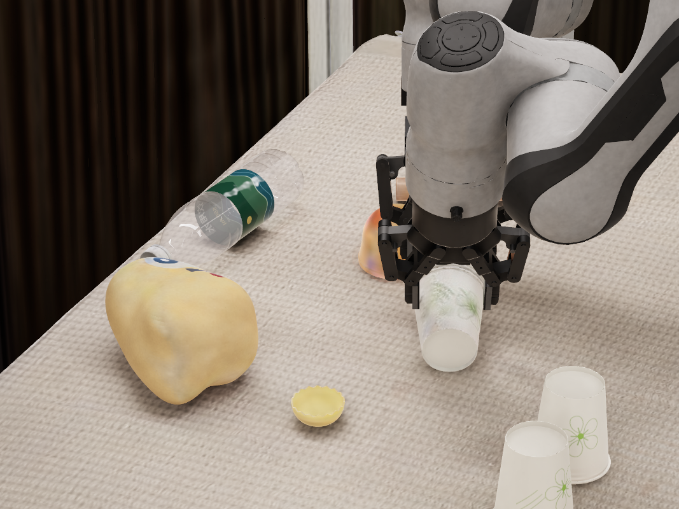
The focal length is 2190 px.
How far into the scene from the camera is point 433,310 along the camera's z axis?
203.1cm

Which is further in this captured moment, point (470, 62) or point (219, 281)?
point (219, 281)

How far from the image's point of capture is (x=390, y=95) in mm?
2541

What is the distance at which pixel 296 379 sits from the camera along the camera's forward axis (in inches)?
80.03

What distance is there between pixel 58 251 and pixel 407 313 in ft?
2.270

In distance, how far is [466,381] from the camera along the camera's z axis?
202.6cm

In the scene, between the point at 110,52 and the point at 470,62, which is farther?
the point at 110,52

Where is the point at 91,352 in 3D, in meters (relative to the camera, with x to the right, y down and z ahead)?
(-0.234, 0.093, 2.076)

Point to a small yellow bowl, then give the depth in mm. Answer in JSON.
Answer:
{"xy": [318, 398], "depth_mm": 1986}

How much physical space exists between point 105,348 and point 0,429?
0.511 feet

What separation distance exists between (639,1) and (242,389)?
1421mm

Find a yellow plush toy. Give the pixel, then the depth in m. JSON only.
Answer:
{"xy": [195, 351], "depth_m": 1.957}

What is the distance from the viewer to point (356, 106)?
2.517 m

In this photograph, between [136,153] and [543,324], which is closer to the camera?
[543,324]

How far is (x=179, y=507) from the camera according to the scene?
1.867 meters

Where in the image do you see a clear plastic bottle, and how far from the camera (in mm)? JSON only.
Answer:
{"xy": [207, 239], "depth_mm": 2175}

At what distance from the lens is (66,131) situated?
8.529ft

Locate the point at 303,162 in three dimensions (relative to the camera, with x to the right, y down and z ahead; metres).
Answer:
(-0.039, -0.101, 2.402)

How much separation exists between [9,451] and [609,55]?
5.197ft

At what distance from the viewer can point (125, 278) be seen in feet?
6.639
